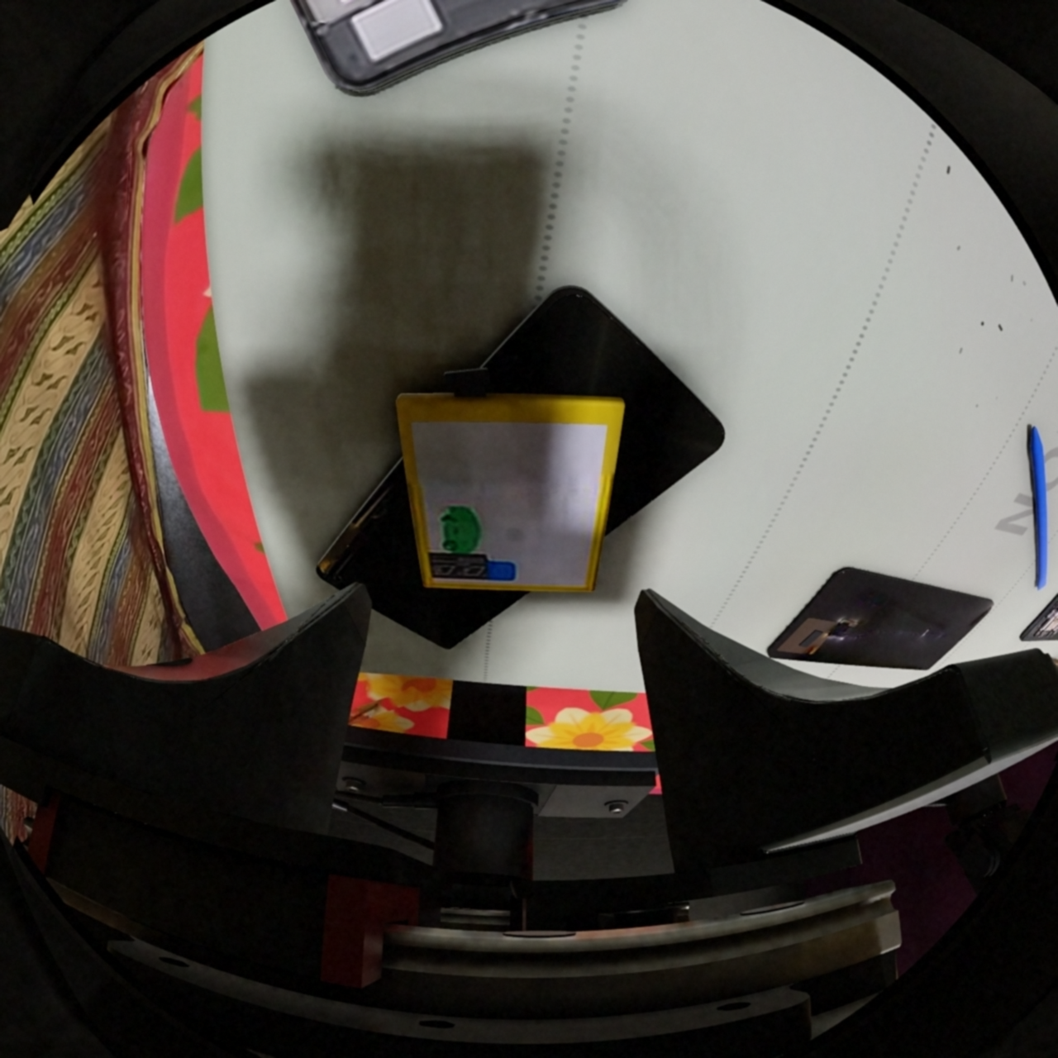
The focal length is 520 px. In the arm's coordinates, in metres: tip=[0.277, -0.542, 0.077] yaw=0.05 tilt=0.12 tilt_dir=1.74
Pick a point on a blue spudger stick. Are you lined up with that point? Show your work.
Blue spudger stick: at (1041, 533)
Going straight down, the gripper lands at: (505, 511)
Offset right in the picture ~ 0.267 m
Offset up in the picture ~ -0.003 m
Picture right, in the arm's axes = (cos(yaw), sin(yaw)) = (cos(0.05), sin(0.05)) = (0.999, 0.050)
Picture up, in the arm's axes = (-sin(yaw), cos(yaw)) = (-0.050, 0.999)
Move = offset right * picture right + offset up * picture up = 0.267 * (0.999, 0.050) + (-0.003) * (-0.050, 0.999) = (0.267, 0.010) m
Target = tip + move = (0.277, -0.542) + (0.267, 0.010) = (0.544, -0.532) m
Distance to move = sqrt(0.267**2 + 0.010**2) = 0.267 m
Lined up (within 0.02 m)? 0.267 >= 0.02, so no
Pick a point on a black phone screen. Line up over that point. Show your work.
Black phone screen: at (582, 337)
Going straight down, the gripper lands at: (505, 511)
Offset right in the picture ~ 0.021 m
Offset up in the picture ~ 0.058 m
Picture right, in the arm's axes = (cos(yaw), sin(yaw)) = (cos(0.05), sin(0.05)) = (0.999, 0.050)
Picture up, in the arm's axes = (-sin(yaw), cos(yaw)) = (-0.050, 0.999)
Move = offset right * picture right + offset up * picture up = 0.021 * (0.999, 0.050) + 0.058 * (-0.050, 0.999) = (0.018, 0.059) m
Target = tip + move = (0.277, -0.542) + (0.018, 0.059) = (0.295, -0.483) m
Distance to move = sqrt(0.018**2 + 0.059**2) = 0.062 m
Already lined up (within 0.02 m)? 0.062 >= 0.02, so no
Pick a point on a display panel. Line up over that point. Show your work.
Display panel: at (883, 612)
Going straight down, the gripper lands at: (505, 511)
Offset right in the picture ~ 0.184 m
Offset up in the picture ~ -0.061 m
Picture right, in the arm's axes = (cos(yaw), sin(yaw)) = (cos(0.05), sin(0.05)) = (0.999, 0.050)
Picture up, in the arm's axes = (-sin(yaw), cos(yaw)) = (-0.050, 0.999)
Move = offset right * picture right + offset up * picture up = 0.184 * (0.999, 0.050) + (-0.061) * (-0.050, 0.999) = (0.187, -0.052) m
Target = tip + move = (0.277, -0.542) + (0.187, -0.052) = (0.464, -0.594) m
Distance to move = sqrt(0.187**2 + (-0.052)**2) = 0.194 m
Already lined up (within 0.02 m)? 0.194 >= 0.02, so no
